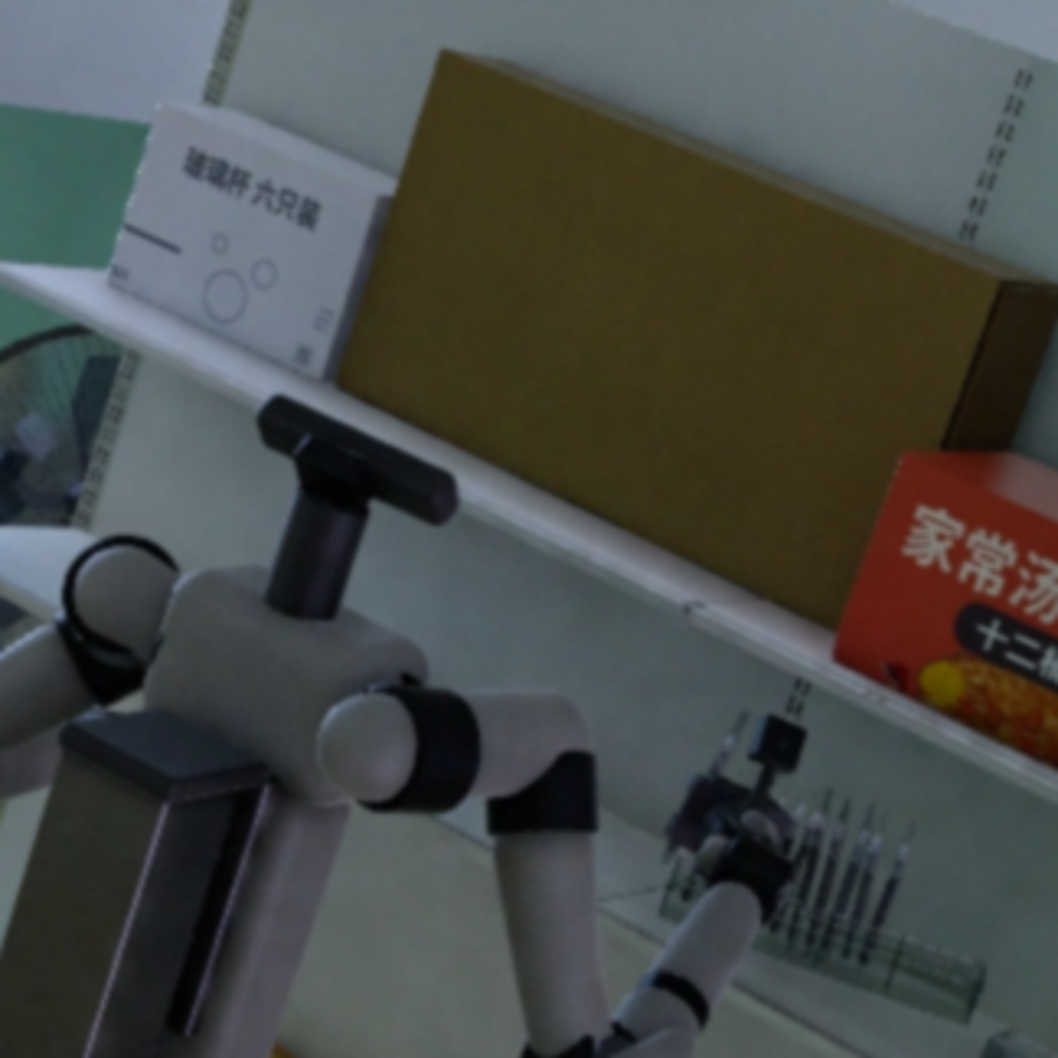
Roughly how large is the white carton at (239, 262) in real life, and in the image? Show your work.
Physical size ≈ 23.9 cm
Edges: (216, 336), (282, 130)
Apparent size = √((282 - 216)² + (336 - 130)²) = 216 px
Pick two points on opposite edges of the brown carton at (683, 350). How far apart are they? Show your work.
Physical size ≈ 37.2 cm
Edges: (613, 524), (759, 163)
Apparent size = √((759 - 613)² + (524 - 163)²) = 389 px
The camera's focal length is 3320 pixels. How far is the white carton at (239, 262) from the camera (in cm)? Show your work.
Distance = focal length · physical size / apparent size = 3320 · 23.9 / 216 = 367.4 cm
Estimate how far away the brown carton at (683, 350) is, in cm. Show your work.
Distance = focal length · physical size / apparent size = 3320 · 37.2 / 389 = 317.5 cm
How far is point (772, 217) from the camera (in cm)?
309.4
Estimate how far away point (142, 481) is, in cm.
367.5
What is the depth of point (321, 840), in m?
2.558
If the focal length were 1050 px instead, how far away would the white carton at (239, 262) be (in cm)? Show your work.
Distance = focal length · physical size / apparent size = 1050 · 23.9 / 216 = 116.2 cm
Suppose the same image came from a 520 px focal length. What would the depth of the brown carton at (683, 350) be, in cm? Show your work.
Distance = focal length · physical size / apparent size = 520 · 37.2 / 389 = 49.7 cm
